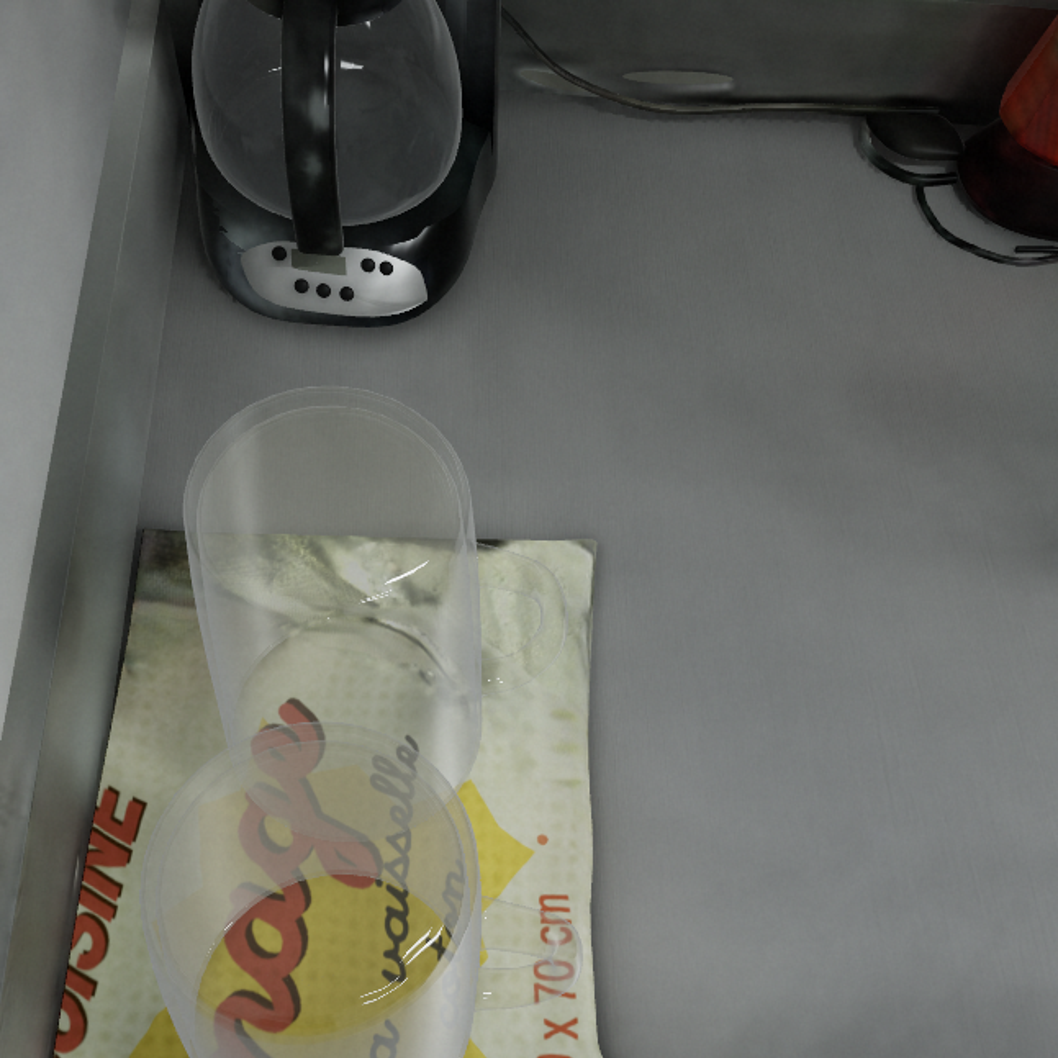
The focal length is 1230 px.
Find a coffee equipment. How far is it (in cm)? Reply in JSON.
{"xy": [315, 100], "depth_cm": 63.8}
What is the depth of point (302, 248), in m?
0.715
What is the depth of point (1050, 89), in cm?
84.1
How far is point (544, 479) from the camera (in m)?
0.742
